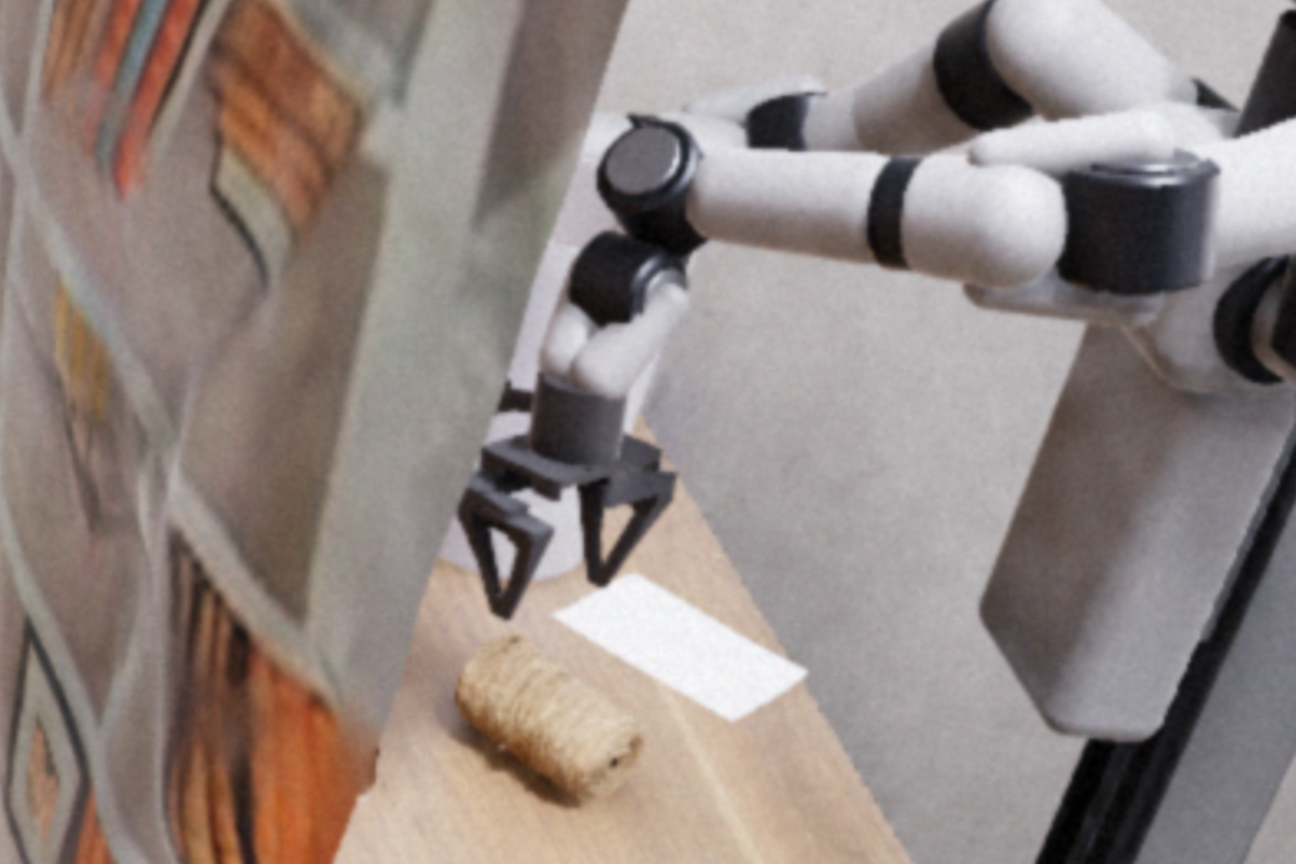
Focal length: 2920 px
**Question:** Before I pick it up, is the brown string spool @ [519, 687] wider than 0.16 feet?
1: No
2: Yes
**Answer:** 2

